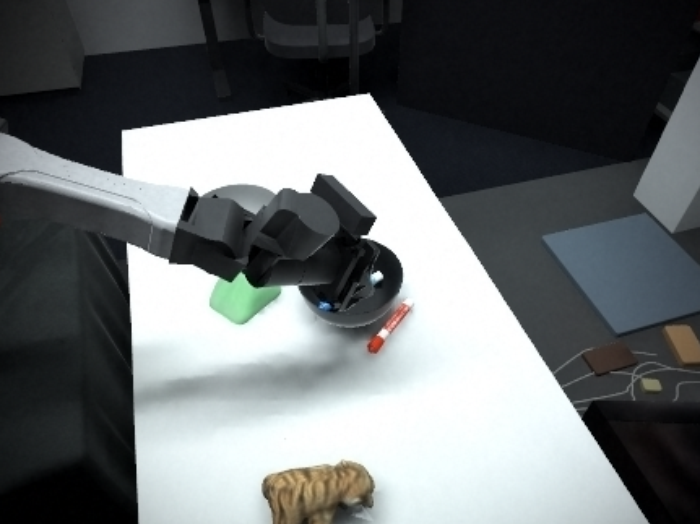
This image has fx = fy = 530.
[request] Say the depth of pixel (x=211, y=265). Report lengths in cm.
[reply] 56.0 centimeters.
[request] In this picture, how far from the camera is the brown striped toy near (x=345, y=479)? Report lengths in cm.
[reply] 61.9 centimeters.
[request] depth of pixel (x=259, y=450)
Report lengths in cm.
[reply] 71.5 centimeters.
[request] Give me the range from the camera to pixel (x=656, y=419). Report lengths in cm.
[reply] 119.4 centimeters.
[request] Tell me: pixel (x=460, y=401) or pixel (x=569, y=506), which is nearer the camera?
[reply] Pixel (x=569, y=506).
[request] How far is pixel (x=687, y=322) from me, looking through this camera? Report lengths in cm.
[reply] 176.8 centimeters.
